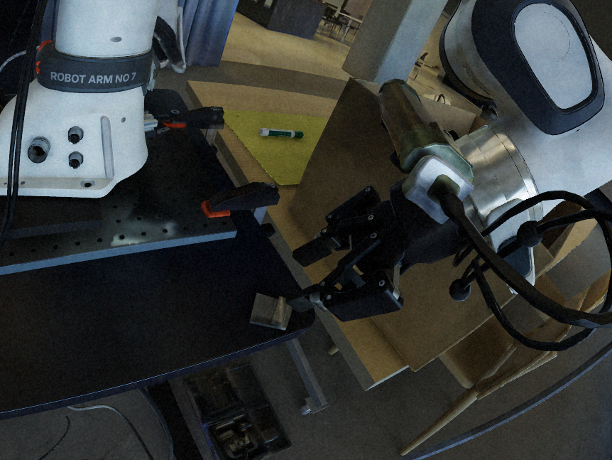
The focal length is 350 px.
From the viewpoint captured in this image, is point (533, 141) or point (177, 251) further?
point (177, 251)

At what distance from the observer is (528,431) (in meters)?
1.305

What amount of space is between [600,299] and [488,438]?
79.0cm

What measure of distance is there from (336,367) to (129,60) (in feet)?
4.036

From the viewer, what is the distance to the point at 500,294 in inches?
13.38

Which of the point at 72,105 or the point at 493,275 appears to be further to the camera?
the point at 493,275

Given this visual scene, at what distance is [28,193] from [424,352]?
52.3 centimetres

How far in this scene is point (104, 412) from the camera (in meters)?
0.810

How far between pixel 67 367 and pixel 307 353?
3.627 ft

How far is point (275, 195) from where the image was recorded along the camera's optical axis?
0.465 m

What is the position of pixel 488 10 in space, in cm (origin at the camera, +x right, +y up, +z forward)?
(11.3, 13.9, 16.6)

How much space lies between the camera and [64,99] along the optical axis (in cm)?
26.8

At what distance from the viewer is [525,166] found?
0.660 feet

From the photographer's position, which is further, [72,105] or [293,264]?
[293,264]

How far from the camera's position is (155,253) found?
0.361 meters

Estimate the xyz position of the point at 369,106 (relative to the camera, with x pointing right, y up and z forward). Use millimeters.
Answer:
(85, 166, 440)

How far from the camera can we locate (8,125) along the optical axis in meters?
0.252
